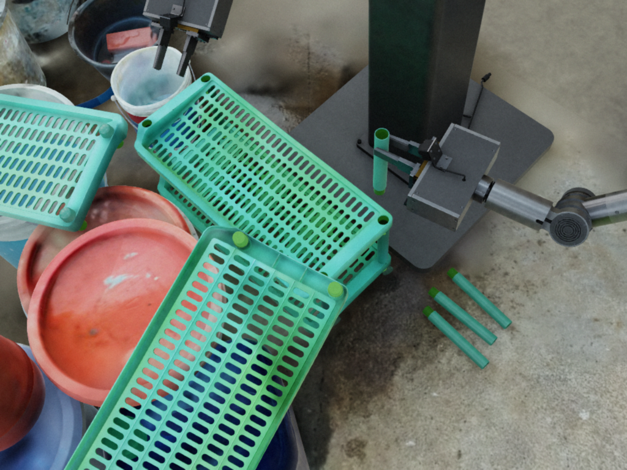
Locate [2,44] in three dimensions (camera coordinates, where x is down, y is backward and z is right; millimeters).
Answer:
(-445, -1616, -728)

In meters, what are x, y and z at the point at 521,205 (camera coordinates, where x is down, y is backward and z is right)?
(-0.042, -1.004, 0.302)

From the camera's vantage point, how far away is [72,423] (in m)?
1.056

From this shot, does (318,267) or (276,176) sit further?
(318,267)

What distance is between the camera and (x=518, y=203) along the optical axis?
100.5 centimetres

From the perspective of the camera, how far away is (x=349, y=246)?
1.292 m

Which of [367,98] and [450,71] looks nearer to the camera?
[450,71]

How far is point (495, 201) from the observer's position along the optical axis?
3.338 ft

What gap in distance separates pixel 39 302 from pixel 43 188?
220 mm

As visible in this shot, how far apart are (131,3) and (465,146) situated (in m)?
1.146

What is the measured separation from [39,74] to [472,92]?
111.4cm

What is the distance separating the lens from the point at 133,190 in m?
1.226

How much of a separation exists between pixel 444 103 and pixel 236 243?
591mm

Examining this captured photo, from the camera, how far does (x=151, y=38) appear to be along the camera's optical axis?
182.7 centimetres

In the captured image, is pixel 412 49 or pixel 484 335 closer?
pixel 412 49

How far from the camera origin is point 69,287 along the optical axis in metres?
1.137

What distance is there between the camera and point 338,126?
1.678 m
